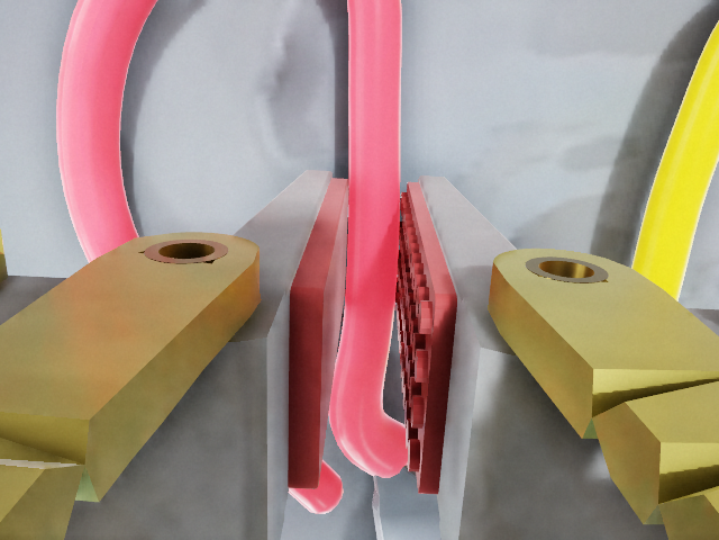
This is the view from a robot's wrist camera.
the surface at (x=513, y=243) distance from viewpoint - 0.124 m
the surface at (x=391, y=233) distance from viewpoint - 0.104 m
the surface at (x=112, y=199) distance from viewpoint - 0.106 m
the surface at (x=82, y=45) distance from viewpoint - 0.095 m
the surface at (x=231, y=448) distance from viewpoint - 0.046 m
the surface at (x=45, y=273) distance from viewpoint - 0.128 m
